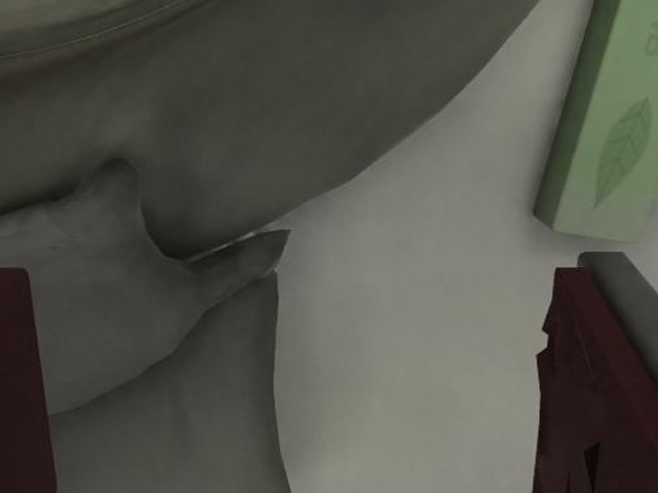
Comparing point 656,304 and point 349,29, the smaller distance from the camera belongs to point 656,304.
In this image, the depth of point 72,346 is roughly one hundred twenty-eight millimetres.
Point 465,388 appears at a camera distance of two hundred nineteen millimetres.
